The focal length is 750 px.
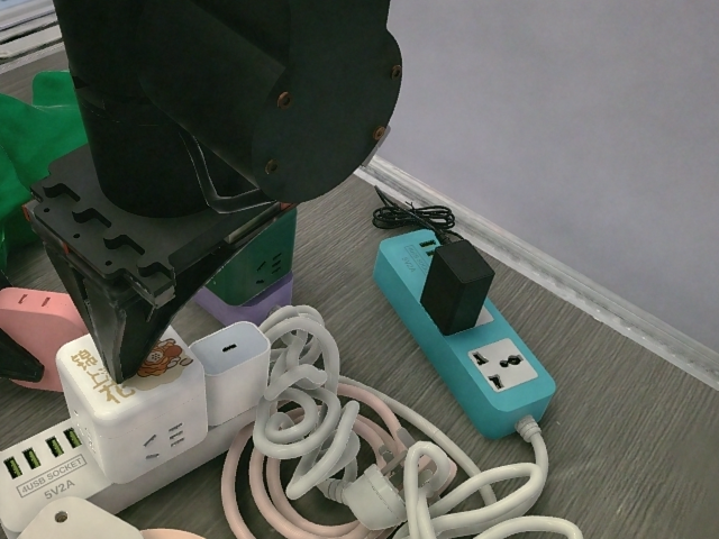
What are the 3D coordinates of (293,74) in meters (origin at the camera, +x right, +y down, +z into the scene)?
(-0.016, -0.048, 0.185)

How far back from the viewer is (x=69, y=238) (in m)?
0.29

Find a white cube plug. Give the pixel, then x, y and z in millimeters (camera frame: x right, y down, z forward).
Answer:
(105, 416), at (-116, 67, 343)

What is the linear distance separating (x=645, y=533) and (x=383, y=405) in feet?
0.56

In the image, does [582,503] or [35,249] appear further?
[35,249]

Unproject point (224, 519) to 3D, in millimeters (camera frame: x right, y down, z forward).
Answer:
(-74, 137, 411)

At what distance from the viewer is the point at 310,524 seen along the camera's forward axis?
1.304 ft

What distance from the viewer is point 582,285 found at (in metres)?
0.60

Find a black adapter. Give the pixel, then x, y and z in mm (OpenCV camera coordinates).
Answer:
(452, 268), at (56, 0, 456)

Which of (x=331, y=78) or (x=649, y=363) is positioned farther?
(x=649, y=363)

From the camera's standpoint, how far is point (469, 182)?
695 mm

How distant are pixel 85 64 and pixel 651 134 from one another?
44.5 centimetres

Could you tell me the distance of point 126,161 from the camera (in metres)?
0.27

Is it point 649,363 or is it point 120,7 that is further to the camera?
point 649,363

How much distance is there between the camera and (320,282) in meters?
0.55

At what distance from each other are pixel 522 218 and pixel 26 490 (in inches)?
18.25

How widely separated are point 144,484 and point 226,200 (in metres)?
0.23

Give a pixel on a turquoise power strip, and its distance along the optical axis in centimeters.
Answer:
[517, 400], 45.6 centimeters

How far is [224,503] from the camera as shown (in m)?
0.40

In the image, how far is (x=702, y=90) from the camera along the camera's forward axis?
0.52 meters
